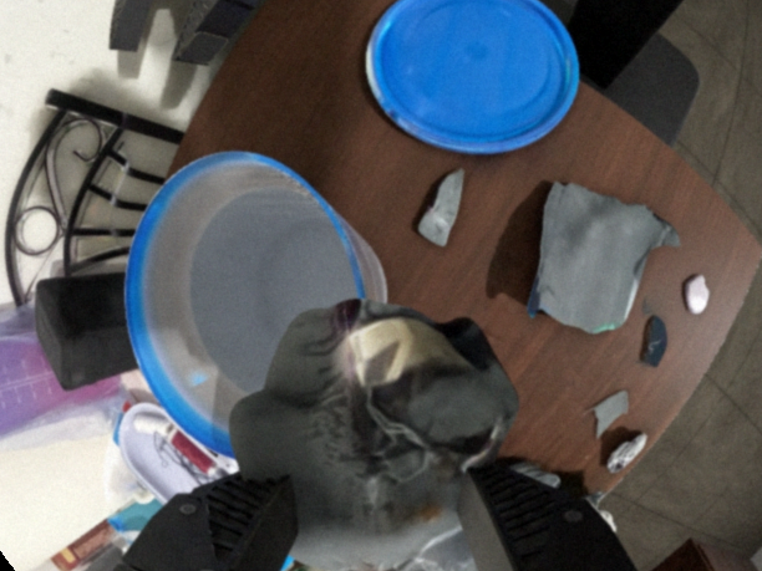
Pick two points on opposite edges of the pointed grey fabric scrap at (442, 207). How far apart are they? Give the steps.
Actual size ≈ 6.2 cm
Edges: (430, 240), (456, 169)
Size in pixels = sqrt((456 - 430)^2 + (240 - 169)^2) = 76 px
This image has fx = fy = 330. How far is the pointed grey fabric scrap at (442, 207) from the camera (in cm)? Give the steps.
Depth = focal length * actual size / size in pixels = 330 * 6.2 / 76 = 26.9 cm
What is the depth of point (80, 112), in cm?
20.4
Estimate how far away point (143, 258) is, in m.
0.184
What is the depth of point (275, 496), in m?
0.076
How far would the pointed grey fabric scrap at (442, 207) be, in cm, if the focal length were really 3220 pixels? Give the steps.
Depth = focal length * actual size / size in pixels = 3220 * 6.2 / 76 = 262.7 cm
